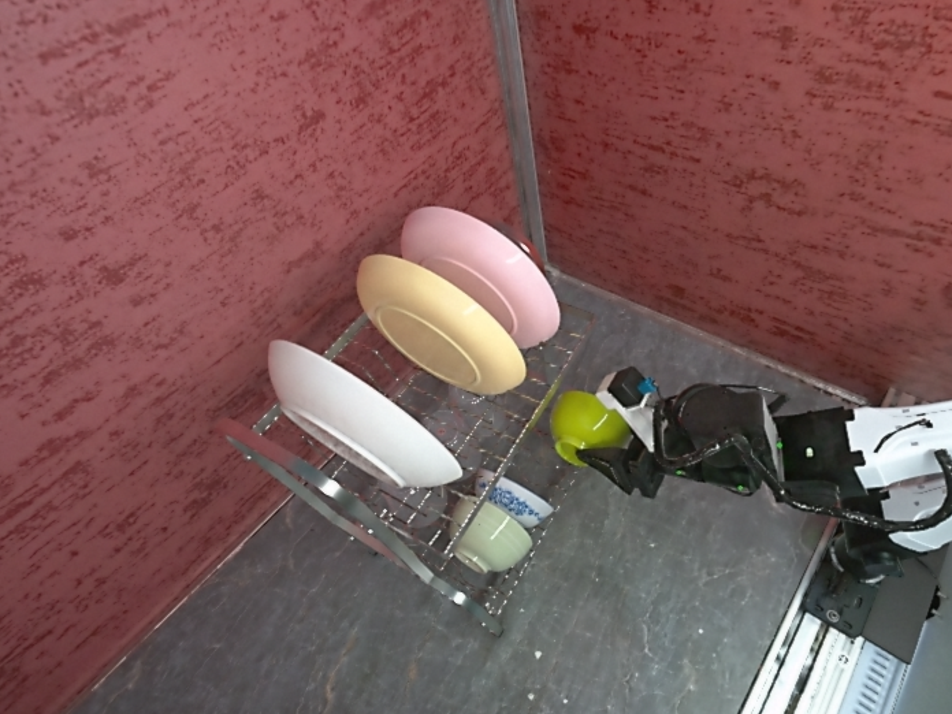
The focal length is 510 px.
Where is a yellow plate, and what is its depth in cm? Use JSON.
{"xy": [394, 305], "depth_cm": 46.1}
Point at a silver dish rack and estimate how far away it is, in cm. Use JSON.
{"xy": [271, 453], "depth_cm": 40.0}
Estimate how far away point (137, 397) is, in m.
0.596
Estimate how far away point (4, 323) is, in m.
0.470
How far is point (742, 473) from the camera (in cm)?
50.2
